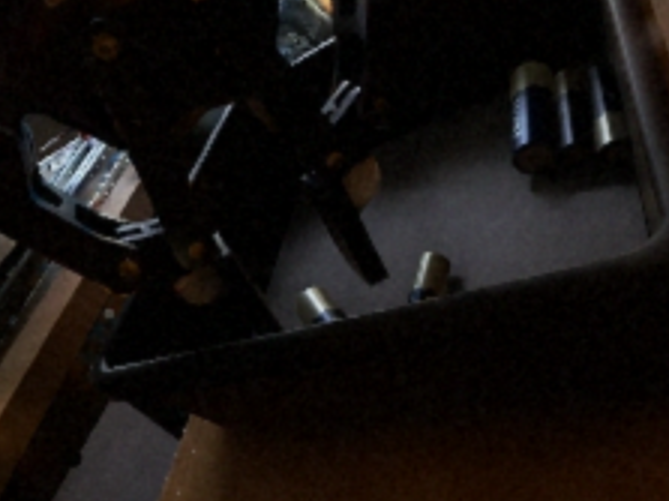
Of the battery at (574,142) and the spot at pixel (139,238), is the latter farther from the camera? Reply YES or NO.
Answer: NO.
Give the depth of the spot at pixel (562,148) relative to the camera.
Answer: That's 19.5 cm.
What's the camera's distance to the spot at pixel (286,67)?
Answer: Maybe 14.6 cm.
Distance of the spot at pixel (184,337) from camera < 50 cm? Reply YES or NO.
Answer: YES.
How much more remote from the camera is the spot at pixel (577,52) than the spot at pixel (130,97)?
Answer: Around 10.3 cm, I think.
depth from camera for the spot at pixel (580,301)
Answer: That's 10.7 cm.
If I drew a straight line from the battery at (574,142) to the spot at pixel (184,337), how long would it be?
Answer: 14.5 cm or so.
